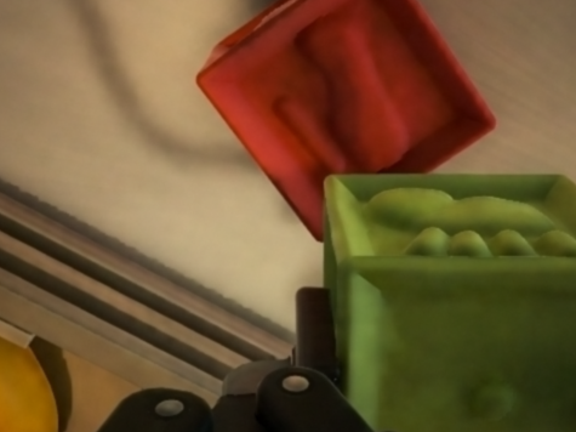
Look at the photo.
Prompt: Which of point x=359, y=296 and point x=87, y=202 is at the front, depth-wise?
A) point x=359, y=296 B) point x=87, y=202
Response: A

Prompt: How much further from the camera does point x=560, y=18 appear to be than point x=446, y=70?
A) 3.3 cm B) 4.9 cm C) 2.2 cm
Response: B

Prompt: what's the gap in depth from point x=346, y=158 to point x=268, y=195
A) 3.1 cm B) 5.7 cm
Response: B

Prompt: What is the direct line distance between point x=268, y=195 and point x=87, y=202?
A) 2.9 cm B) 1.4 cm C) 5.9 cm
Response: C

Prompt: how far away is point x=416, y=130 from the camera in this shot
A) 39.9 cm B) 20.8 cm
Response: B

